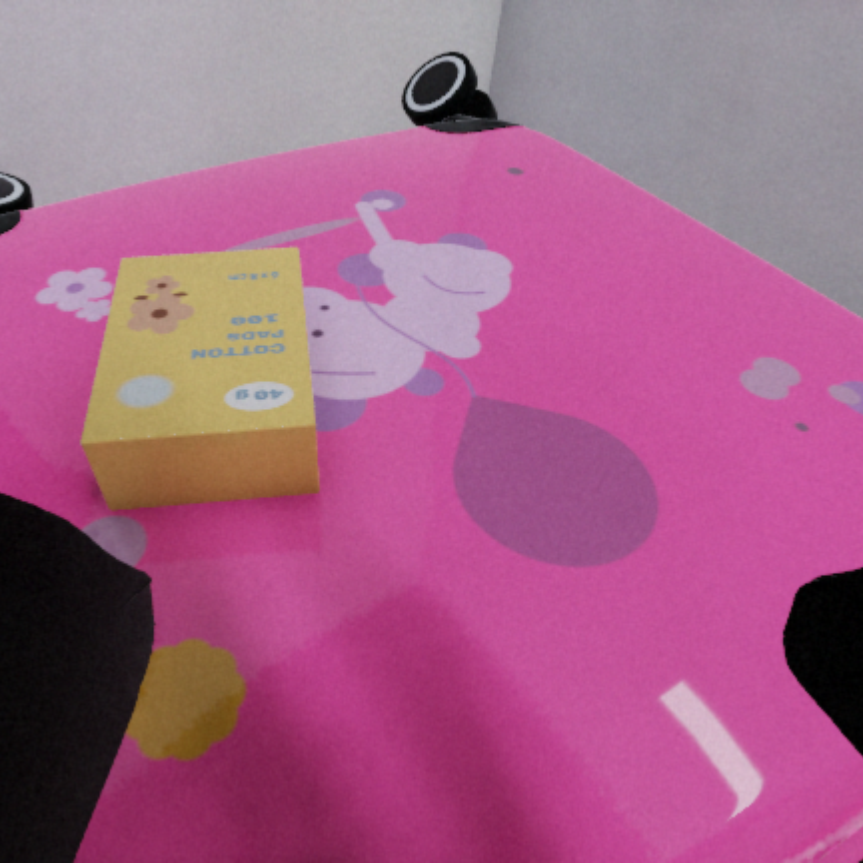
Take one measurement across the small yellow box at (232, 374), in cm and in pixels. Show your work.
Actual span: about 6.5 cm
Endpoints: (92, 386), (311, 368)
Apparent span = sqrt((311 - 92)^2 + (386 - 368)^2) = 220 px
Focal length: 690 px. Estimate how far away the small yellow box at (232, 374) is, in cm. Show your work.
Depth = focal length * actual span / apparent span = 690 * 6.5 / 220 = 20.4 cm
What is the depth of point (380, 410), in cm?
24.1
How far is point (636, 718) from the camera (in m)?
0.171
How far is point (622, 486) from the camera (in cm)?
21.9
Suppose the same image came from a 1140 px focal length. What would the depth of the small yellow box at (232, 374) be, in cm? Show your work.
Depth = focal length * actual span / apparent span = 1140 * 6.5 / 220 = 33.7 cm
